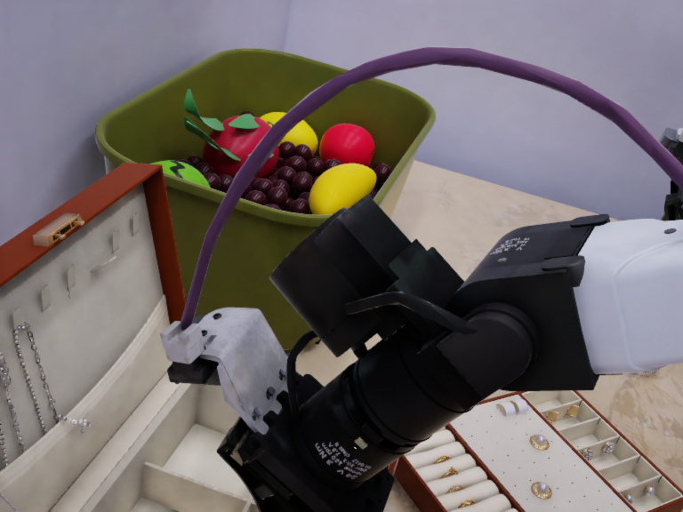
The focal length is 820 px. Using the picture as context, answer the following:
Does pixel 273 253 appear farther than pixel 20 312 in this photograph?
Yes

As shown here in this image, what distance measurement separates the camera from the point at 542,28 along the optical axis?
3.702 feet

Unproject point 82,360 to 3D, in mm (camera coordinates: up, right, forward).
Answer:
(-66, -165, 519)

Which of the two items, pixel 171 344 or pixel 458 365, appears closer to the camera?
pixel 458 365

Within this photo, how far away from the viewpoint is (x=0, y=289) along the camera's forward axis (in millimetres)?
442

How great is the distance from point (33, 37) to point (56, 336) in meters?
0.262

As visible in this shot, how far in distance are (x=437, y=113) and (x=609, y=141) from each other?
0.253 meters

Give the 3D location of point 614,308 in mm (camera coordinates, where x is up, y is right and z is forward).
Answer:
(-22, 113, 338)

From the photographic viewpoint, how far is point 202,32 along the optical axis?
930 millimetres

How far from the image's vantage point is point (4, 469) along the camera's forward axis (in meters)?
0.452

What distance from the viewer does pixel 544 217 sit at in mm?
1121

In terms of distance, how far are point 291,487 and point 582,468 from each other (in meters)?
0.317

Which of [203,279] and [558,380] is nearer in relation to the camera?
[558,380]

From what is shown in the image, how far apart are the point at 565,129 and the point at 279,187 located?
1.771 feet

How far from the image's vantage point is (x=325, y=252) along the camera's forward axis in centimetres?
41.1

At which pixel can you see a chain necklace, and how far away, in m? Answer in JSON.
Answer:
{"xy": [6, 384], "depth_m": 0.445}

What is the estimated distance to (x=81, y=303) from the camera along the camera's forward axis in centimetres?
51.3

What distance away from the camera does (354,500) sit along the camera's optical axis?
1.522 feet
